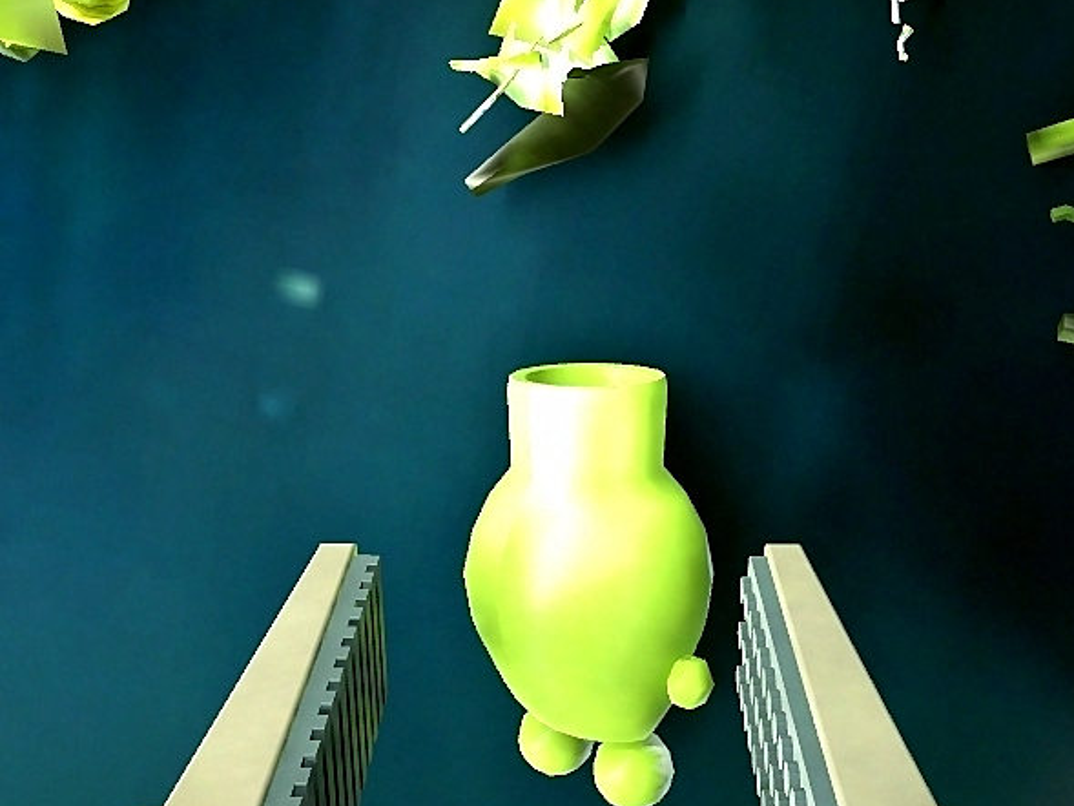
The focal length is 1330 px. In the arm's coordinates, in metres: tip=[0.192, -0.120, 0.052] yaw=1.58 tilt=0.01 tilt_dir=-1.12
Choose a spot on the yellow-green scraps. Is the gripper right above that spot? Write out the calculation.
Yellow-green scraps: pixel (549, 50)
Spot straight below the gripper: (567, 514)
Error right in the picture: about -0.002 m
Error up in the picture: about 0.065 m
Picture right, in the arm's axes = (cos(yaw), sin(yaw)) = (cos(1.58), sin(1.58)) = (-0.009, 1.000)
Picture up, in the arm's axes = (-sin(yaw), cos(yaw)) = (-1.000, -0.009)
Move = error right * picture right + error up * picture up = -0.002 * (-0.009, 1.000) + 0.065 * (-1.000, -0.009) = (-0.065, -0.003) m
New position = tip + move = (0.192, -0.120) + (-0.065, -0.003) = (0.127, -0.123) m
Distance to move = sqrt((-0.065)^2 + (-0.003)^2) = 0.065 m
Lined up (within 0.02 m)? 0.065 >= 0.02, so no
